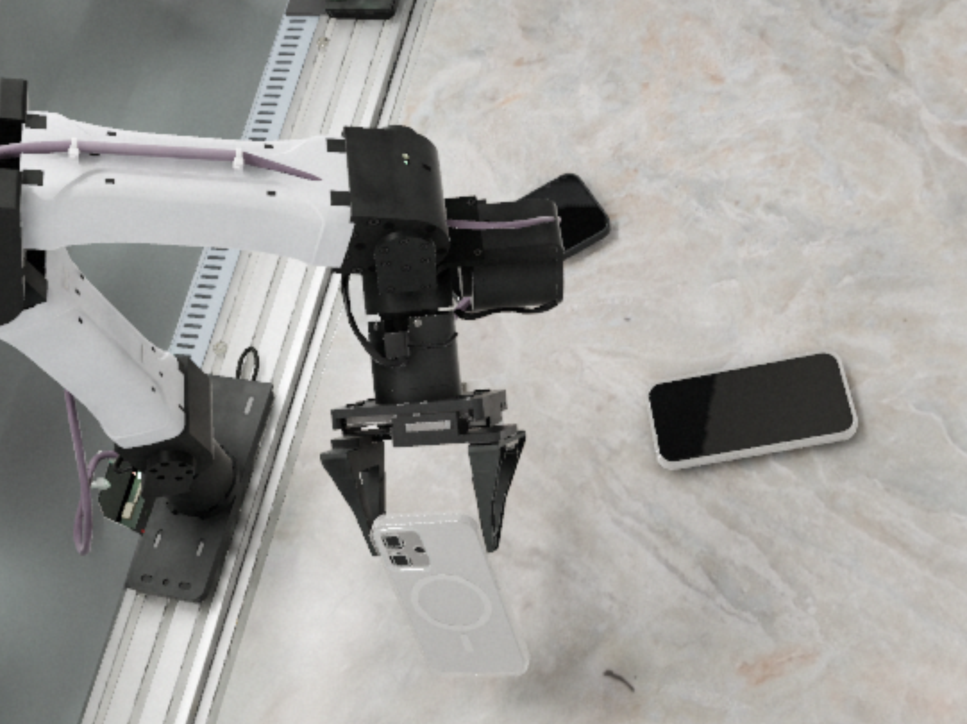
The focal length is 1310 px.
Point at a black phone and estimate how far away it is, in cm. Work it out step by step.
Position in the image: (782, 394)
Edges: (654, 425), (845, 389)
Size in the image = sqrt((845 - 654)^2 + (425 - 389)^2) = 194 px
Actual size: about 14.5 cm
Distance from the camera = focal length * actual size / size in the image = 1310 * 14.5 / 194 = 97.9 cm
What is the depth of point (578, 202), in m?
1.131
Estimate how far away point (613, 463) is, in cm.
103.0
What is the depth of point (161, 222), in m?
0.733
